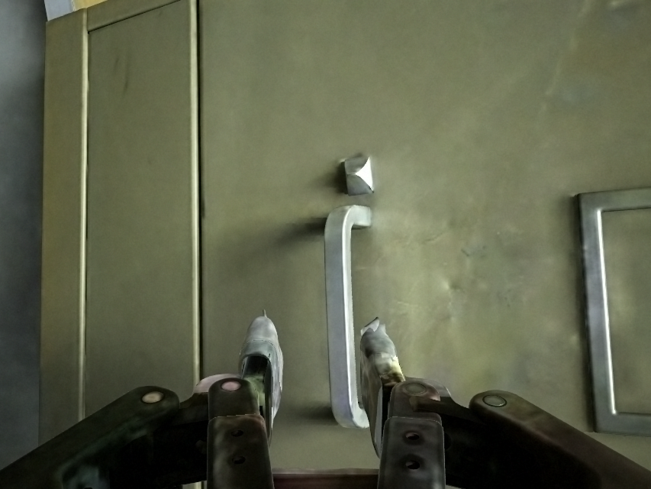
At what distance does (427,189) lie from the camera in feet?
0.825

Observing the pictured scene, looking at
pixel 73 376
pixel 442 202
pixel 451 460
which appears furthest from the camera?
pixel 73 376

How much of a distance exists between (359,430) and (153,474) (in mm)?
138

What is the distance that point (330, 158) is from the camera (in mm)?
274

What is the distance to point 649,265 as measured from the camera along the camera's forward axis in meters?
0.212

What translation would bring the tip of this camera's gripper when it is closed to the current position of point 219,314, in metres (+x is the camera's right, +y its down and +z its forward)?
(-0.053, 0.002, 0.094)

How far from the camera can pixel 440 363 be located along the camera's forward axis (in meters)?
0.244

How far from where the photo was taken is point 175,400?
0.448ft

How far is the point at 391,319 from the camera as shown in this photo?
25.5cm

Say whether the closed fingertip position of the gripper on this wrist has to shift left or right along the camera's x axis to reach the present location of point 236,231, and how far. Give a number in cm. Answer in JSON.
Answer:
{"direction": "left", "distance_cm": 4.4}

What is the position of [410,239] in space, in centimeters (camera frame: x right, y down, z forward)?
(3.7, -0.2, 25.3)

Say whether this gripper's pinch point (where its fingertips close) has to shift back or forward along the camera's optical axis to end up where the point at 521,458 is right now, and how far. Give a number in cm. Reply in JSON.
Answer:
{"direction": "back", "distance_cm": 6.1}

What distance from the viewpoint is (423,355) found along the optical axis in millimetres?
248

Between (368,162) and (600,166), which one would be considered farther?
(368,162)

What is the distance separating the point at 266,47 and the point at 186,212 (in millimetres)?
95

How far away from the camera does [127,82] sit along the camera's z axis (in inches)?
13.26

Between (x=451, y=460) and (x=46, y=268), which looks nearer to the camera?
(x=451, y=460)

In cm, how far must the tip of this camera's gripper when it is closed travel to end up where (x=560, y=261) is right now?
9.9

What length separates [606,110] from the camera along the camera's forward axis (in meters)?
0.222

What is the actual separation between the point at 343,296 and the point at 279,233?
0.065m

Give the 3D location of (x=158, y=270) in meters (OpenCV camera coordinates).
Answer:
(-0.092, 0.014, 0.316)

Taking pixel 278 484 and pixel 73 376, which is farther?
pixel 73 376

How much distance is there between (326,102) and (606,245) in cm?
13.8

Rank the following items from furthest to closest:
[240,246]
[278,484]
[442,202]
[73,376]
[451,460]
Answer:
[73,376] → [240,246] → [442,202] → [451,460] → [278,484]

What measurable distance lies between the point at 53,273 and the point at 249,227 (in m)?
0.146

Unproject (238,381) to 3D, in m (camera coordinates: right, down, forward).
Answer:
(-0.022, 0.034, 0.145)
